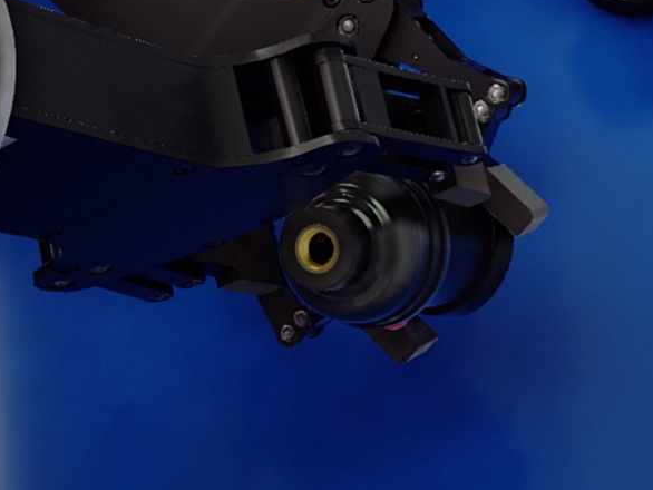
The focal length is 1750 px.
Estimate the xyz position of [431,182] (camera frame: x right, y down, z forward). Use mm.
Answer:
(24, -14, 395)

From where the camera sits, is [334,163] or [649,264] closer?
[334,163]

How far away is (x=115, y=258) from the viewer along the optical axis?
386 millimetres

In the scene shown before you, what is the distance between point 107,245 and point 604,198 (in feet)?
0.713

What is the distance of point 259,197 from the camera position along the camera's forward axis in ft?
1.209

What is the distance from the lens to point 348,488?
1.641ft

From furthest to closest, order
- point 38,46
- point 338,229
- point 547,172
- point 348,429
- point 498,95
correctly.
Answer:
1. point 547,172
2. point 348,429
3. point 498,95
4. point 338,229
5. point 38,46

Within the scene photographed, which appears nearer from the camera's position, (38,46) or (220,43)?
(38,46)

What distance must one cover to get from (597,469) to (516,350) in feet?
0.148

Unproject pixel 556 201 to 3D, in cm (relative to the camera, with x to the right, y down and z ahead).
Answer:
(7.2, -1.4, 54.8)

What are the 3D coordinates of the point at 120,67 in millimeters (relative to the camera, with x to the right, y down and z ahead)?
(-39, -34, 333)

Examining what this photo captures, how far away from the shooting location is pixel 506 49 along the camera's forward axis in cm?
58.3

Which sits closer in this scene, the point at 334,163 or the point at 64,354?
the point at 334,163

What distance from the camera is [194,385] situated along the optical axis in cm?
52.3

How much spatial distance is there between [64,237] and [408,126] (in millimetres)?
81

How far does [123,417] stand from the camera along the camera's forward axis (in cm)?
51.9

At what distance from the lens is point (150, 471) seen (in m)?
0.509

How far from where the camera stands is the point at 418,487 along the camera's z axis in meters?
0.498

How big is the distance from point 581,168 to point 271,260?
145mm

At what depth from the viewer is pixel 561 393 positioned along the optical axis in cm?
51.0

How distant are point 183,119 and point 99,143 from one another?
2.7cm

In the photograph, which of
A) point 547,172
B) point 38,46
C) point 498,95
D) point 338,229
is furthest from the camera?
point 547,172

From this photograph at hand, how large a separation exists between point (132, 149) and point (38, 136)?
2.2 centimetres
